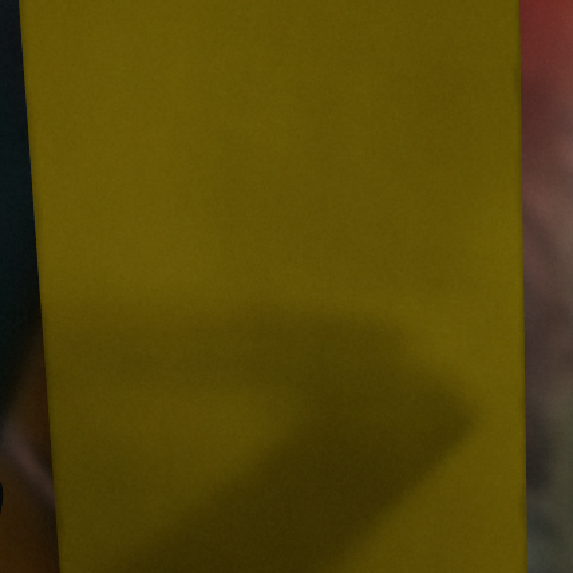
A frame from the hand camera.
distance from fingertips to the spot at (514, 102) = 6.0 cm.
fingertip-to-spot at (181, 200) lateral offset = 2.1 cm to the left.
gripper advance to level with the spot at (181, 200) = 3.4 cm.
